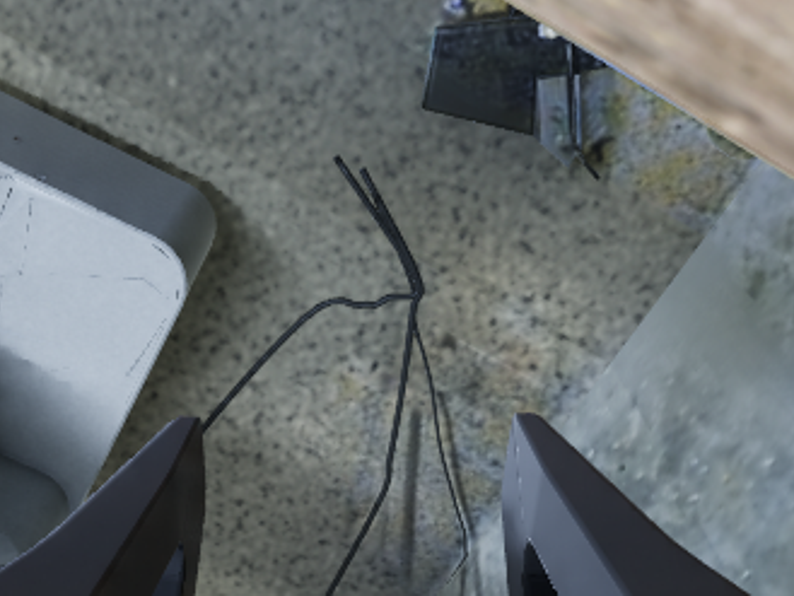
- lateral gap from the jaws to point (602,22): 2 inches right.
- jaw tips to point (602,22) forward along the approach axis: 4 inches.
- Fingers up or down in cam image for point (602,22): Up.
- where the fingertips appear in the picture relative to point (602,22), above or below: Below.
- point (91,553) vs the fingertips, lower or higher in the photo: Lower.
